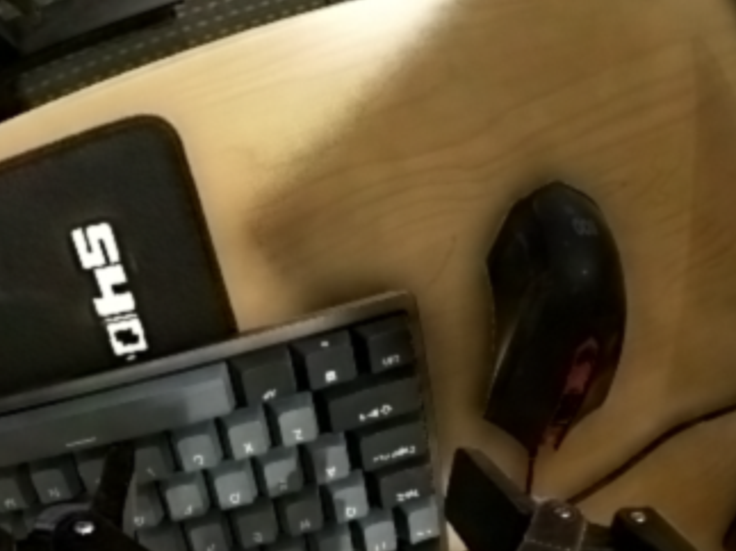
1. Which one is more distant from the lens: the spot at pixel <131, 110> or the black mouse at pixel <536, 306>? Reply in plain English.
The black mouse at pixel <536, 306>, it's more distant.
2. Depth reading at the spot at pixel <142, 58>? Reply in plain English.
Approximately 91 centimetres.
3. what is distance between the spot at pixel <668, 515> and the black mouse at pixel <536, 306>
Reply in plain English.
Just about 21 centimetres.
